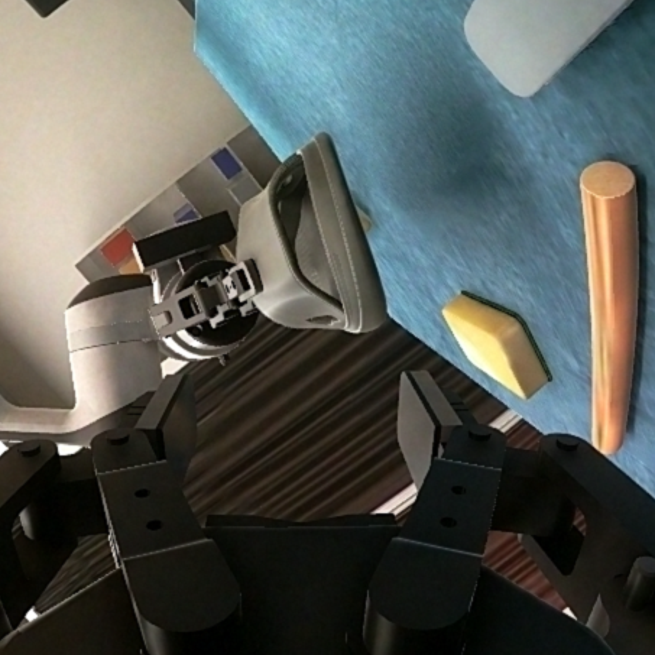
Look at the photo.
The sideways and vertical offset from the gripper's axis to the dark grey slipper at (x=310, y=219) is 0.5 inches to the right and 1.2 inches up.
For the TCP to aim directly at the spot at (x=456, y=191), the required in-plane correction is 4.5 inches to the right and 2.2 inches up.
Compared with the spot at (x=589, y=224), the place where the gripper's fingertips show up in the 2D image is lower.
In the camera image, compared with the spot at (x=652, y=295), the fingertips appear lower.
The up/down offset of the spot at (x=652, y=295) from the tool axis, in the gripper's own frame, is 0.9 inches up.
